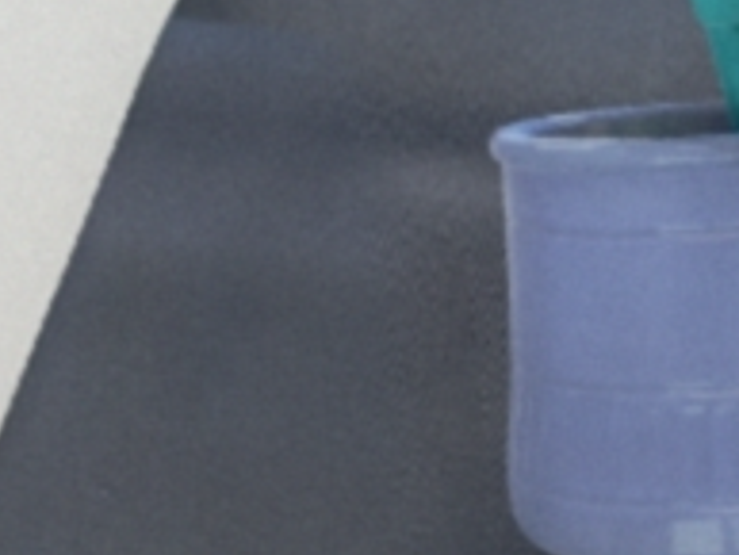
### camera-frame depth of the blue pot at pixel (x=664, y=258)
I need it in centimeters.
Approximately 38.9 centimeters

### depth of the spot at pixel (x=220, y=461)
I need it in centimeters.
Approximately 49.2 centimeters

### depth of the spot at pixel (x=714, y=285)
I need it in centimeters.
Approximately 38.9 centimeters

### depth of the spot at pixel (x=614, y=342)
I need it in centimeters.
Approximately 39.5 centimeters

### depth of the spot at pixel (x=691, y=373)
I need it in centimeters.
Approximately 39.1 centimeters

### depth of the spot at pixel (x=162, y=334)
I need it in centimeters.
Approximately 51.6 centimeters

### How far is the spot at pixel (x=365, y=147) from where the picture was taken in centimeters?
Approximately 54.2 centimeters

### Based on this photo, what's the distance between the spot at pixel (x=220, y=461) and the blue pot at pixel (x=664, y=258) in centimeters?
Approximately 13.6 centimeters

